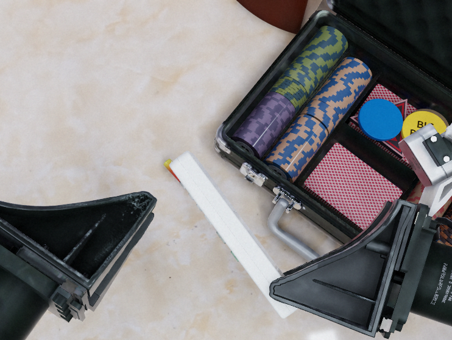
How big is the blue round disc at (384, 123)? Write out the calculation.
True size ~ 4.9 cm
Opposite edges: (364, 103), (396, 136)
Apparent size = sqrt((396 - 364)**2 + (136 - 103)**2) = 46 px
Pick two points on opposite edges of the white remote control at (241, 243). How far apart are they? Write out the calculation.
True size ~ 14.8 cm
Opposite edges: (177, 157), (293, 312)
Apparent size = sqrt((293 - 177)**2 + (312 - 157)**2) = 194 px
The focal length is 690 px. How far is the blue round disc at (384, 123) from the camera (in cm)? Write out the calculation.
Depth = focal length * true size / apparent size = 690 * 4.9 / 46 = 73.5 cm
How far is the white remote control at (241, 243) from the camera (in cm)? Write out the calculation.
Depth = focal length * true size / apparent size = 690 * 14.8 / 194 = 52.6 cm
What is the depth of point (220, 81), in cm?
79.6
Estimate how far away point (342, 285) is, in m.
0.514
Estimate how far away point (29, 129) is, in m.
0.762
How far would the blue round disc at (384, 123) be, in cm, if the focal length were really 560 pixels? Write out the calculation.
Depth = focal length * true size / apparent size = 560 * 4.9 / 46 = 59.7 cm
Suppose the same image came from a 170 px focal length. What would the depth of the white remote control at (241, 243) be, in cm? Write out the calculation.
Depth = focal length * true size / apparent size = 170 * 14.8 / 194 = 13.0 cm
